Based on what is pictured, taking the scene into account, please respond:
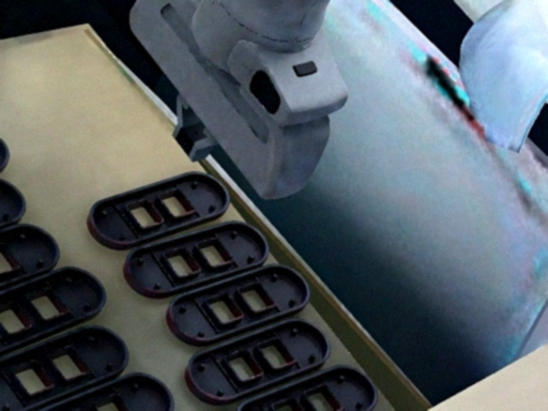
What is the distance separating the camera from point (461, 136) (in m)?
1.868

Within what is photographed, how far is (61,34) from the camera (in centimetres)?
181.9

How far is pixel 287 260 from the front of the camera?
185.0 centimetres

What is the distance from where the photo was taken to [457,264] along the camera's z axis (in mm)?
1926

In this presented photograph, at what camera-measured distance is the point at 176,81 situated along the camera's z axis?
64.43 inches

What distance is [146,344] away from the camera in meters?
1.626

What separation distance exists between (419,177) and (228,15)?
1.446 ft

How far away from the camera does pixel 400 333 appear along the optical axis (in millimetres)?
2001

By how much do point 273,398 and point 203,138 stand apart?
8.34 inches

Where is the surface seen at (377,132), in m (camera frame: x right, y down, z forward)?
(0.095, -0.068, 1.939)

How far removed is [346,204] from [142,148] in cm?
30.1

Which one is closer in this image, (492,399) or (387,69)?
(492,399)

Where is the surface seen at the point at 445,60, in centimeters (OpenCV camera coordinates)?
(15.2, -12.8, 186.1)

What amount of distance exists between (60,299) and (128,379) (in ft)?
0.274

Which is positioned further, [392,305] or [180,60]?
[392,305]

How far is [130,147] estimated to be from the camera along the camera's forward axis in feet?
5.779

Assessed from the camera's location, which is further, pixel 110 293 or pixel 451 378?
pixel 451 378
